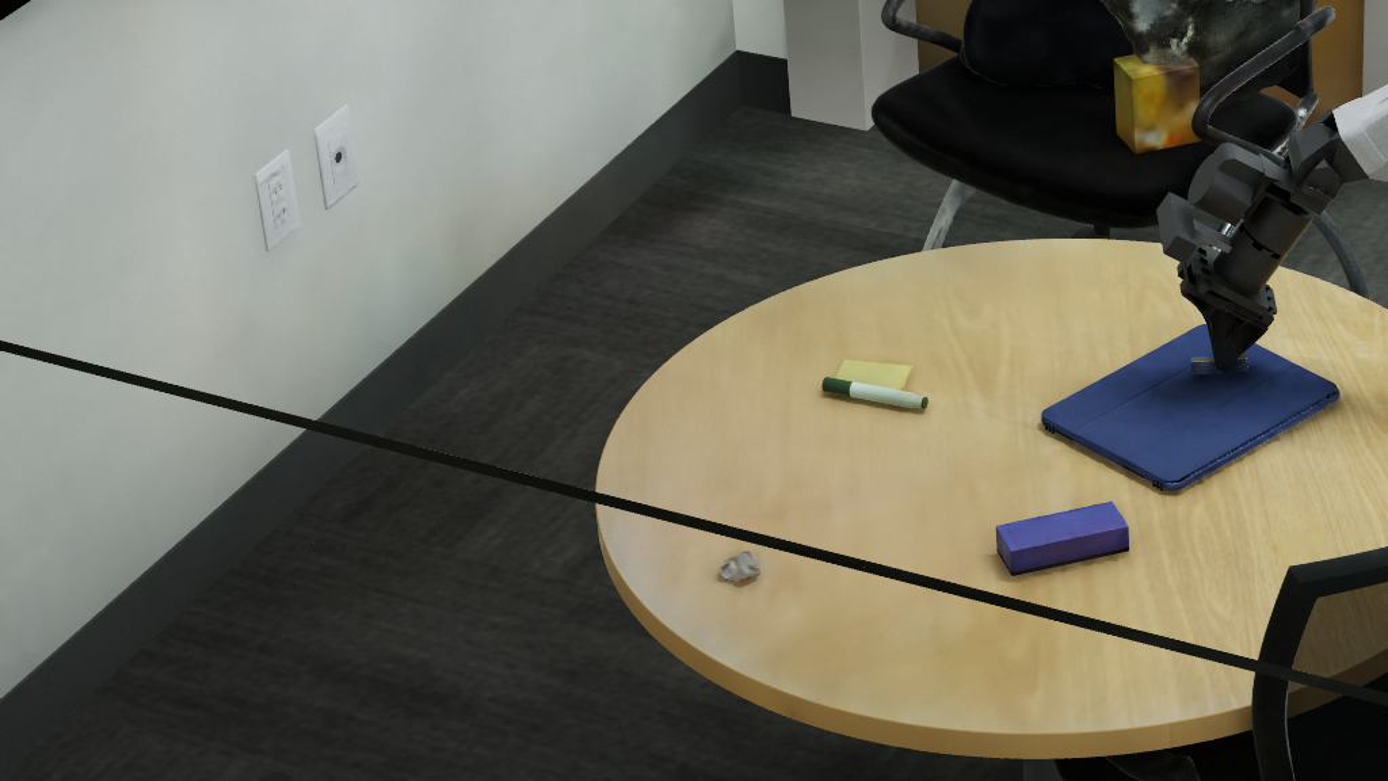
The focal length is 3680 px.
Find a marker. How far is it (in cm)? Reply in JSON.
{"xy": [841, 384], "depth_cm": 390.4}
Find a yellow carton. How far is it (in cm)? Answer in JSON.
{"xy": [1146, 90], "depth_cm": 477.5}
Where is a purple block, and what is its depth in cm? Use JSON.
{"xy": [1106, 534], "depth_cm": 360.3}
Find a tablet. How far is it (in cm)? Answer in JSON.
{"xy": [1162, 408], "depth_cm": 381.0}
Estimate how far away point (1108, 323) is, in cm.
399.6
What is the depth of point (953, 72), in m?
5.05
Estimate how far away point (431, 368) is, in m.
5.36
